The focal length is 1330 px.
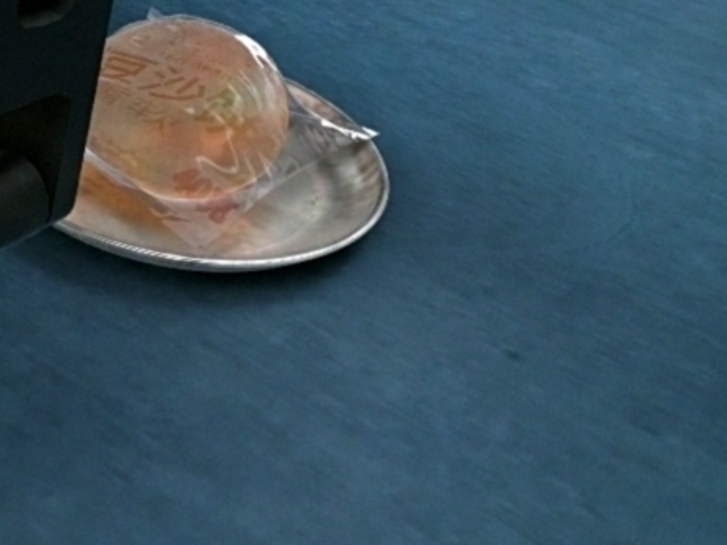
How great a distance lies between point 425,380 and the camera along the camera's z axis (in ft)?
1.250

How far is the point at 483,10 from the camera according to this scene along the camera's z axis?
0.629 metres

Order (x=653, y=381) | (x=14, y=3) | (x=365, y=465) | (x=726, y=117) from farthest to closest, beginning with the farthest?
(x=726, y=117)
(x=653, y=381)
(x=365, y=465)
(x=14, y=3)

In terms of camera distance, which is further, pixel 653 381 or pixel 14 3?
pixel 653 381

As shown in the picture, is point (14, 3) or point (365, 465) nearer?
point (14, 3)

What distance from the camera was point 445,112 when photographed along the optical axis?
52.8 cm

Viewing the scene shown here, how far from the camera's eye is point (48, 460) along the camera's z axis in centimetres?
31.7

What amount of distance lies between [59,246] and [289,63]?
17.1 cm

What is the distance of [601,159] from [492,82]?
0.064 meters

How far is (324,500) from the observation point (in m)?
0.331

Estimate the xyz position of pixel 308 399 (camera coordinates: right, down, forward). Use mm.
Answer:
(-15, 34, 361)

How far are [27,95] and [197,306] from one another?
0.229m

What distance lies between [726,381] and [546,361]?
60 mm

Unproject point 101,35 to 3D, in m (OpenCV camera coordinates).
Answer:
(-0.032, -0.029, 0.162)

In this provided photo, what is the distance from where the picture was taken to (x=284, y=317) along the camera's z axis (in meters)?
0.389

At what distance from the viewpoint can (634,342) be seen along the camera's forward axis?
0.425 metres

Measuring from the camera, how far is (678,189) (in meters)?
0.523
